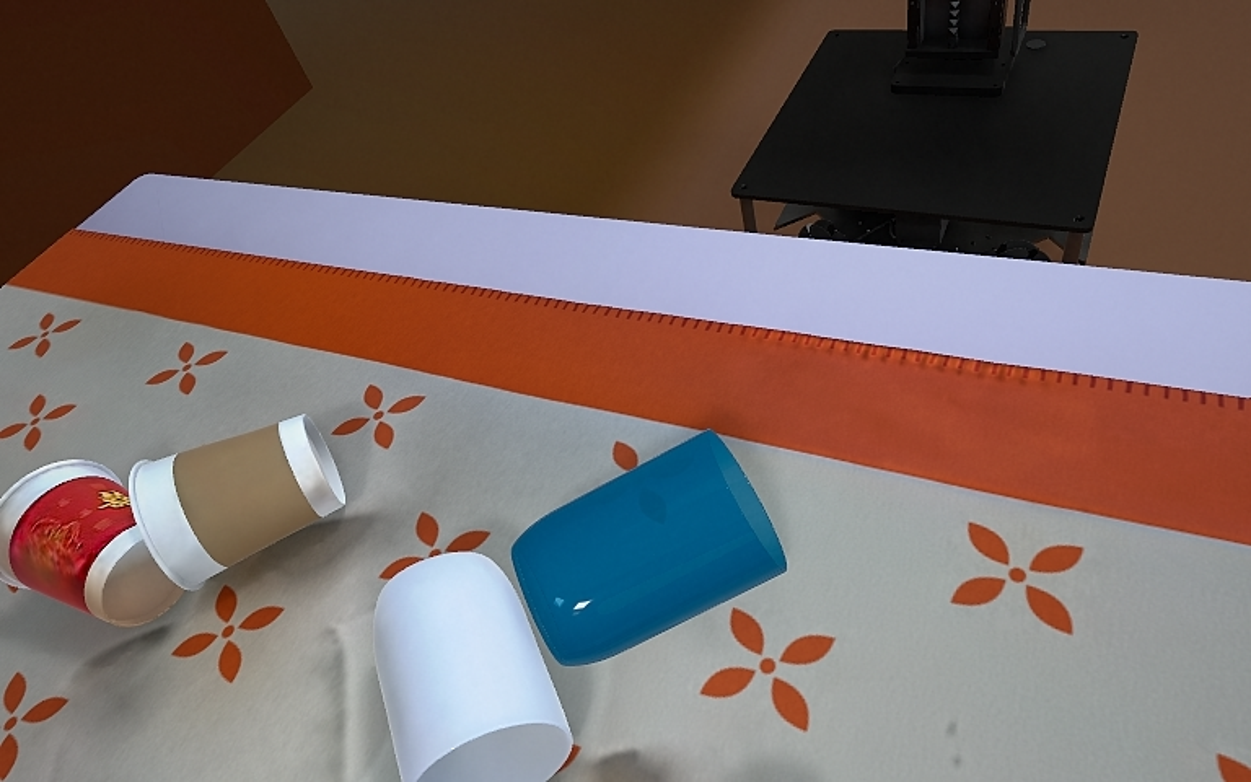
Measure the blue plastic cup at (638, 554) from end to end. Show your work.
Physical span ≈ 10.2 cm
Endpoints: (529, 609), (757, 495)
Span in the image = √((757 − 529)² + (609 − 495)²) = 255 px
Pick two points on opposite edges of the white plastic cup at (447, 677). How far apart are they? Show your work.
Physical span ≈ 6.3 cm
Endpoints: (383, 692), (542, 657)
Span in the image = √((542 − 383)² + (692 − 657)²) = 163 px
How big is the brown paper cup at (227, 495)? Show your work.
Physical span ≈ 10.4 cm
Endpoints: (143, 537), (327, 446)
Span in the image = √((327 − 143)² + (537 − 446)²) = 205 px
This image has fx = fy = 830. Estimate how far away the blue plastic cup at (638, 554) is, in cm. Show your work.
Distance = focal length × physical span ÷ span in the image = 830 × 10.2 ÷ 255 = 33.2 cm
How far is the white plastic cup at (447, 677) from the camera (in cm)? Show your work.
Distance = focal length × physical span ÷ span in the image = 830 × 6.3 ÷ 163 = 32.1 cm
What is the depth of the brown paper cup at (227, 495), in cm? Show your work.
Distance = focal length × physical span ÷ span in the image = 830 × 10.4 ÷ 205 = 42.1 cm
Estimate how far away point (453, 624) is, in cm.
32.9
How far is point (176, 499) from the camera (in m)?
0.403
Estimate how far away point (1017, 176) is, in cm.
114.8
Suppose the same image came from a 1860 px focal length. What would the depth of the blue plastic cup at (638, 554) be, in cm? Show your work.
Distance = focal length × physical span ÷ span in the image = 1860 × 10.2 ÷ 255 = 74.4 cm
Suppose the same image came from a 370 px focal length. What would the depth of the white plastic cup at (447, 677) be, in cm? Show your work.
Distance = focal length × physical span ÷ span in the image = 370 × 6.3 ÷ 163 = 14.3 cm
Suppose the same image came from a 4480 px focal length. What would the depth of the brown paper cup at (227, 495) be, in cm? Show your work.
Distance = focal length × physical span ÷ span in the image = 4480 × 10.4 ÷ 205 = 227.3 cm
